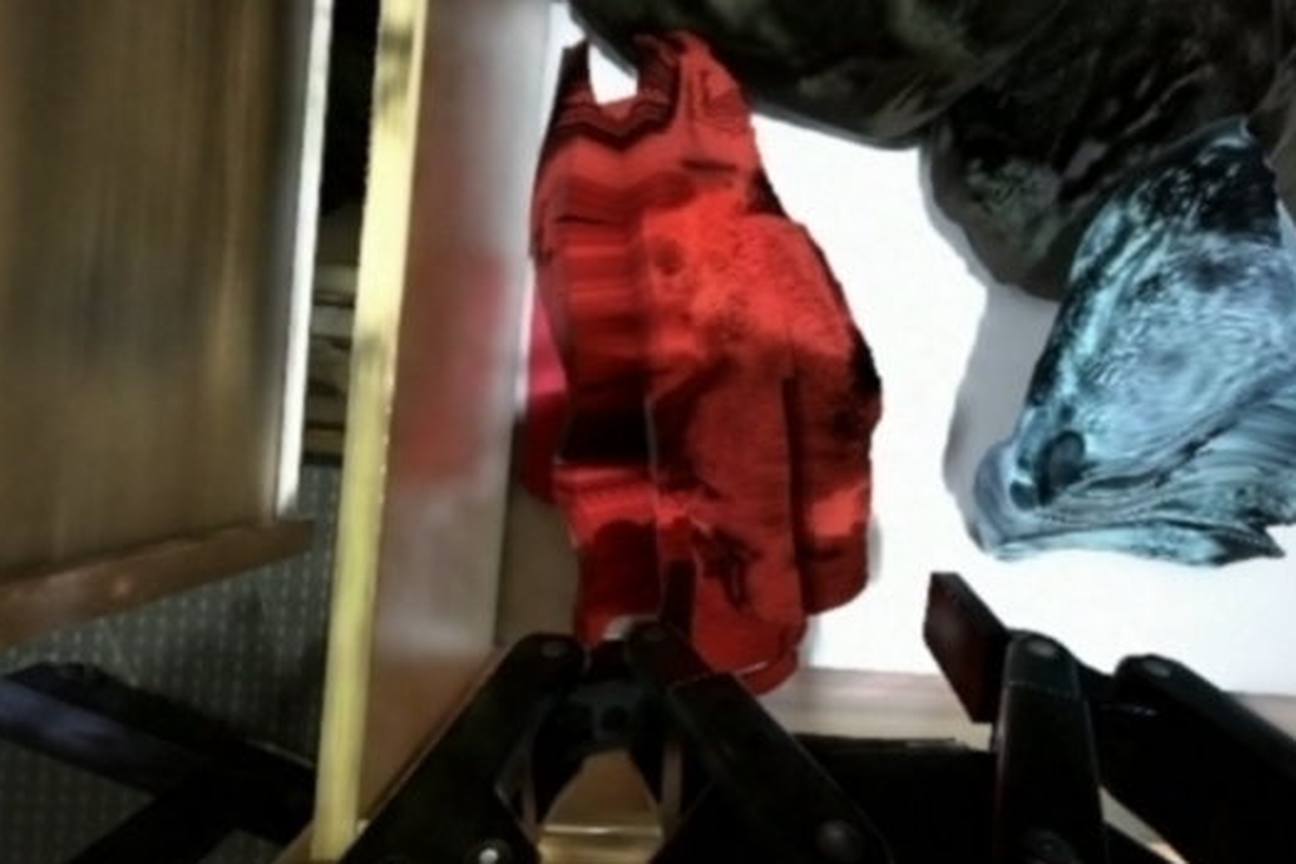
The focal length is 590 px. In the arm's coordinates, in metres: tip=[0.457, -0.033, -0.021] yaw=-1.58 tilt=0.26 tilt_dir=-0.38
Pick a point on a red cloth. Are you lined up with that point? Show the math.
Red cloth: pixel (744, 460)
Where the gripper would land: (770, 549)
Error right in the picture ≈ -0.011 m
Error up in the picture ≈ 0.034 m
Picture right, in the arm's axes = (cos(yaw), sin(yaw)) = (cos(-1.58), sin(-1.58)) = (-0.009, -1.000)
Picture up, in the arm's axes = (-sin(yaw), cos(yaw)) = (1.000, -0.009)
Move = error right × picture right + error up × picture up = -0.011 × (-0.009, -1.000) + 0.034 × (1.000, -0.009) = (0.034, 0.011) m
Goal = tip + move = (0.457, -0.033) + (0.034, 0.011) = (0.491, -0.022) m
Distance to move = √(0.034² + 0.011²) = 0.036 m
Lined up (within 0.02 m)? 0.036 ≥ 0.02, so no
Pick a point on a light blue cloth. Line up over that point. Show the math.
Light blue cloth: pixel (1242, 391)
Where the gripper would land: (770, 549)
Error right in the picture ≈ 0.175 m
Error up in the picture ≈ 0.068 m
Picture right, in the arm's axes = (cos(yaw), sin(yaw)) = (cos(-1.58), sin(-1.58)) = (-0.009, -1.000)
Picture up, in the arm's axes = (-sin(yaw), cos(yaw)) = (1.000, -0.009)
Move = error right × picture right + error up × picture up = 0.175 × (-0.009, -1.000) + 0.068 × (1.000, -0.009) = (0.066, -0.176) m
Goal = tip + move = (0.457, -0.033) + (0.066, -0.176) = (0.523, -0.209) m
Distance to move = √(0.066² + (-0.176)²) = 0.188 m
Lined up before the move (within 0.02 m)? 0.188 ≥ 0.02, so no
